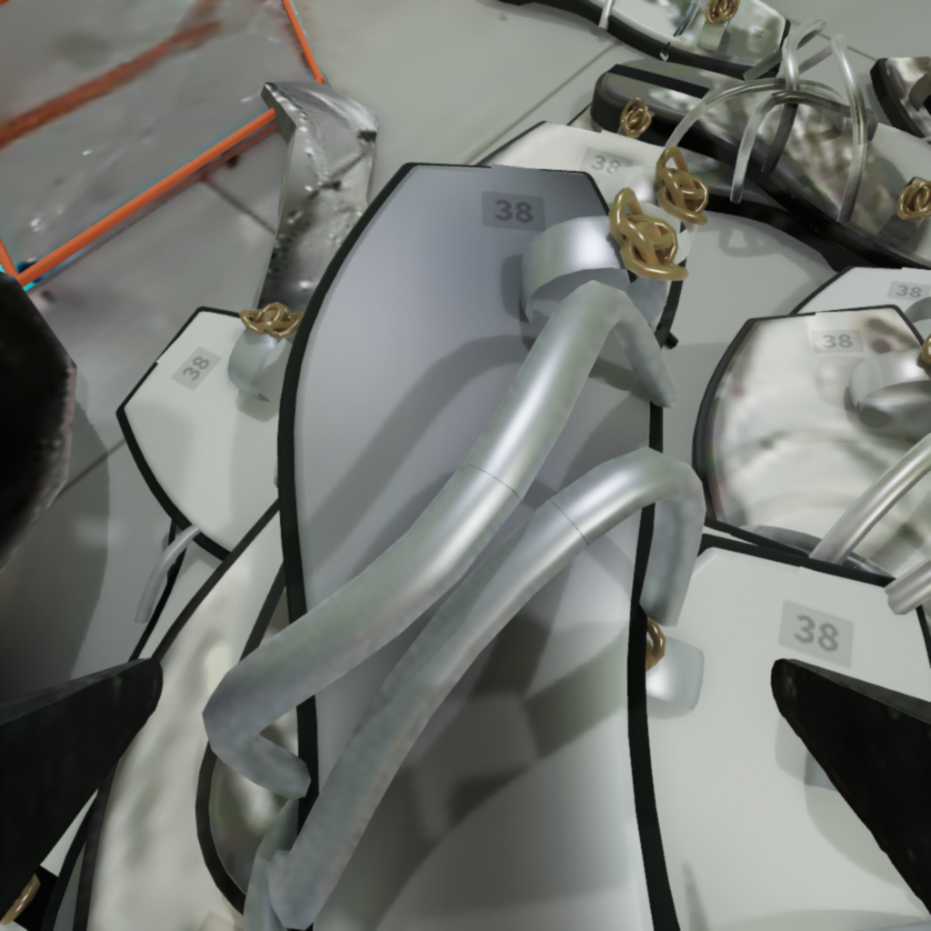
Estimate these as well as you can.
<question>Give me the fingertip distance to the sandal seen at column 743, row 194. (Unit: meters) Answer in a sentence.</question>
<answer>Right now, the sandal seen at column 743, row 194 is 0.354 m from the gripper tips.</answer>
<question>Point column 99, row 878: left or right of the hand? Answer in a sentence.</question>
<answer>To reach point column 99, row 878, the hand has to go left.</answer>
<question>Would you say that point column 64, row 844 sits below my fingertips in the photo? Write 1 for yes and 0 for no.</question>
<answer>1.</answer>
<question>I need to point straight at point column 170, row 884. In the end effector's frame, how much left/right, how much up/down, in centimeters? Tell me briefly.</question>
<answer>Go 7.0 cm to the left and 7.0 cm down.</answer>
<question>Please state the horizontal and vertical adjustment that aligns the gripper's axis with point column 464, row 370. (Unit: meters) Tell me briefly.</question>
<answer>Move 0.001 m to the left and 0.049 m up.</answer>
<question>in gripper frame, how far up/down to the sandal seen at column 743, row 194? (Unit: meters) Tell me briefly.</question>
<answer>Go 0.166 m up.</answer>
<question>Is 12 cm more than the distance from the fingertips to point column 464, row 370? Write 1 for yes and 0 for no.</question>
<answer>1</answer>
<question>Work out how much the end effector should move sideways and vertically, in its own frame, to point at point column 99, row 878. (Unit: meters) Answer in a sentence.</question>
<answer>The gripper should go 0.086 m to the left and 0.069 m down.</answer>
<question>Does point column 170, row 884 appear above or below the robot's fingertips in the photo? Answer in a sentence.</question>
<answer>Point column 170, row 884 appears below the robot's fingertips in the photo.</answer>
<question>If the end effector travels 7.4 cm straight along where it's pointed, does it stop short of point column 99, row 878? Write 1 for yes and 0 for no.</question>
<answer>0</answer>
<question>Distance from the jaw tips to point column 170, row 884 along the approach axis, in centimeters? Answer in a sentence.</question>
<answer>To be level with point column 170, row 884, the gripper must still advance 3.1 cm.</answer>
